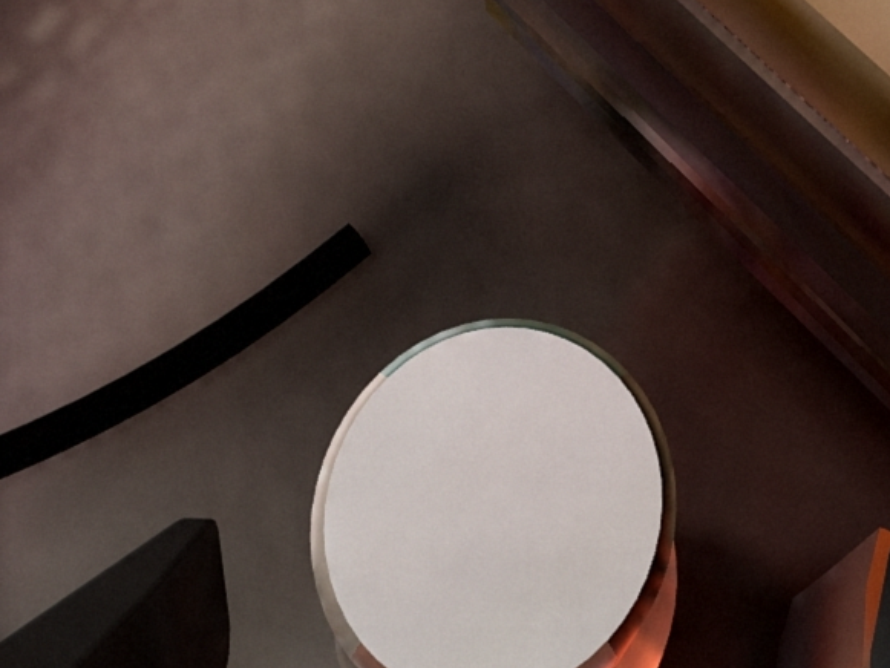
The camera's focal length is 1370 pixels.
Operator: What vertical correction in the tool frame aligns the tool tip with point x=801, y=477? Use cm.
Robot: Down by 4.0 centimetres.
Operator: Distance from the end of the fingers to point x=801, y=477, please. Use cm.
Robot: ~8.4 centimetres.
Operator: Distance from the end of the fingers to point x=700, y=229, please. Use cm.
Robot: ~9.8 centimetres.
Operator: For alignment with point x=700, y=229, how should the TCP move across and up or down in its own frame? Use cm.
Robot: Right by 1.9 centimetres and down by 1.5 centimetres.
